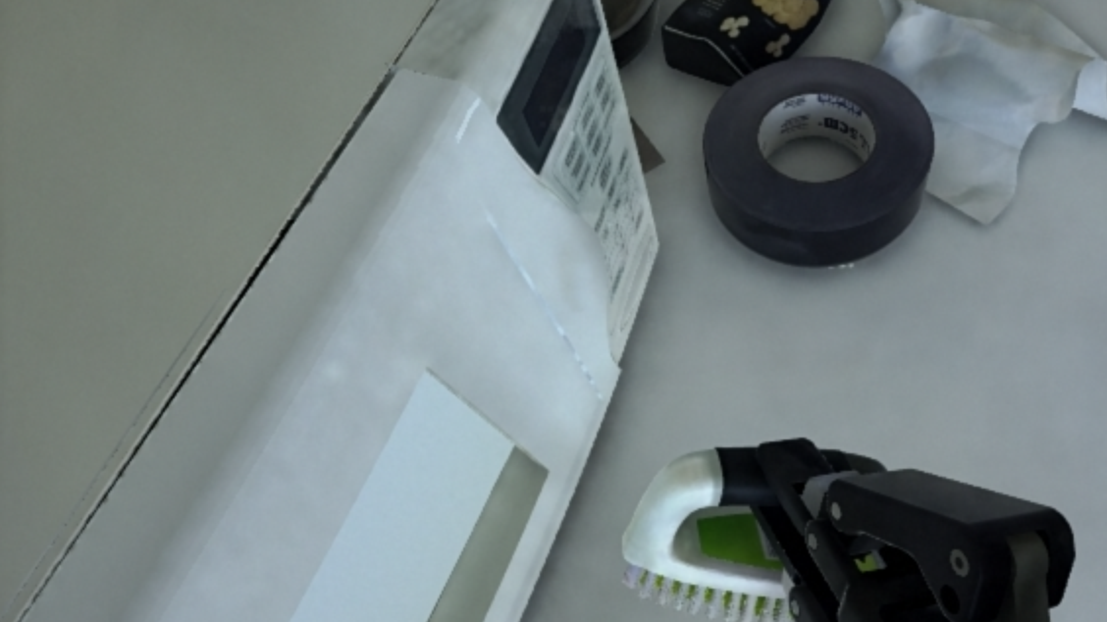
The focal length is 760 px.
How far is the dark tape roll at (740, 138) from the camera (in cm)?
48.9
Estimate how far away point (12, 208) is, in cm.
25.1
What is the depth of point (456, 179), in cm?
24.7
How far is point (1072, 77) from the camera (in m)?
0.477
